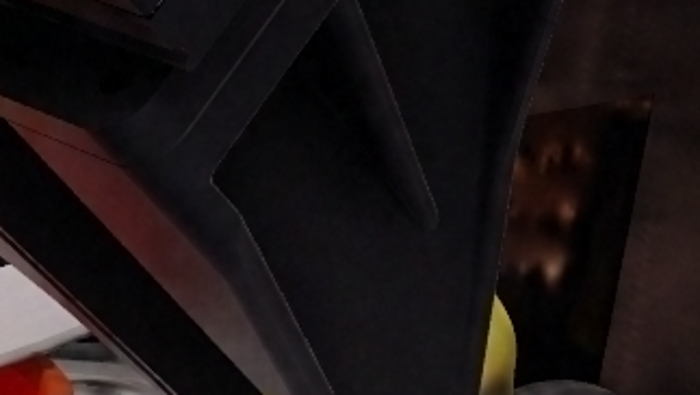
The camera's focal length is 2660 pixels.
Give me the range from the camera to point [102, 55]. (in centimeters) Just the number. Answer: 21.7
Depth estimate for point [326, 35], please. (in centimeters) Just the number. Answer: 23.3
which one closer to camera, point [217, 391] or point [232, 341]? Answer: point [232, 341]
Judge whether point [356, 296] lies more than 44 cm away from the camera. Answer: Nope.
